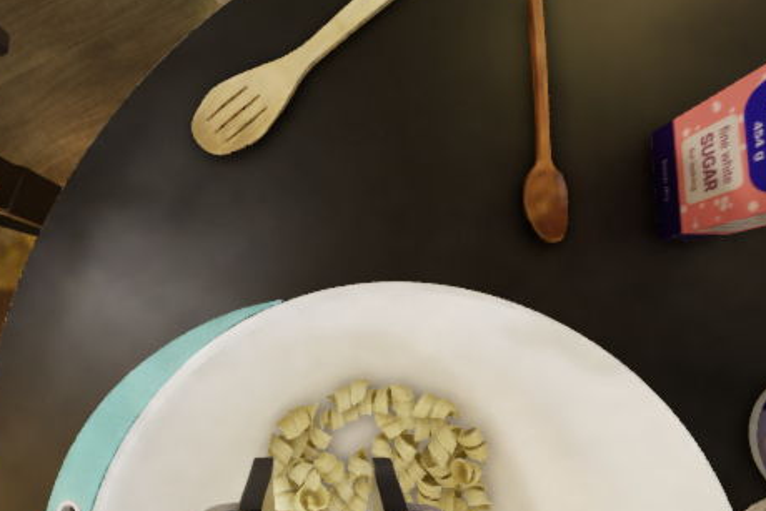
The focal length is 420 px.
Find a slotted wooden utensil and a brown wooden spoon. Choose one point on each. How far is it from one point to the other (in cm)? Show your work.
Slotted wooden utensil: pixel (273, 92), depth: about 36.8 cm
Brown wooden spoon: pixel (547, 187), depth: about 36.2 cm
Gap in the image plane: about 24.8 cm
Depth gap = 36.8 - 36.2 = 0.6 cm
Distance = sqrt(gap in the image plane^2 + depth gap^2) = sqrt(24.8^2 + 0.6^2) = 24.8 cm
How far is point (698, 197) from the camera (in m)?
0.32
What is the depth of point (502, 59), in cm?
37.9
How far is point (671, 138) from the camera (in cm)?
34.8
